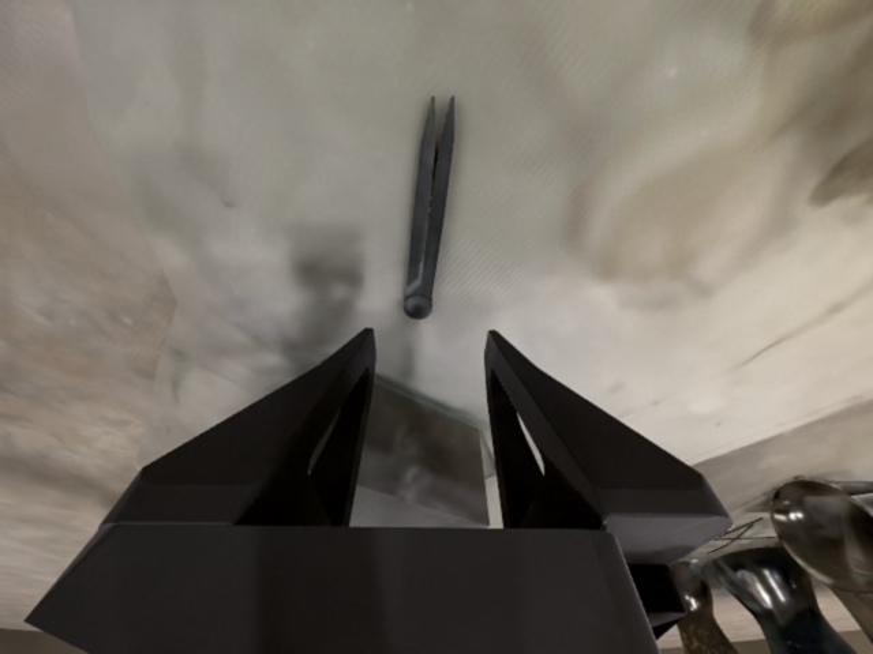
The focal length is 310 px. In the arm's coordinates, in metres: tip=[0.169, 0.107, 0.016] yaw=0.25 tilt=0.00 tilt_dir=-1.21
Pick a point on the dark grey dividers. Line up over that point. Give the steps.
Dark grey dividers: at (422, 290)
Going straight down, the gripper lands at: (433, 235)
Offset right in the picture ≈ -0.007 m
Offset up in the picture ≈ -0.041 m
Picture right, in the arm's axes = (cos(yaw), sin(yaw)) = (cos(0.25), sin(0.25)) = (0.969, 0.247)
Picture up, in the arm's axes = (-sin(yaw), cos(yaw)) = (-0.247, 0.969)
Move = offset right × picture right + offset up × picture up = -0.007 × (0.969, 0.247) + (-0.041) × (-0.247, 0.969) = (0.003, -0.041) m
Goal = tip + move = (0.169, 0.107) + (0.003, -0.041) = (0.172, 0.066) m
Length of the move = √(0.003² + (-0.041)²) = 0.041 m
Lined up already (within 0.02 m)? 0.041 ≥ 0.02, so no
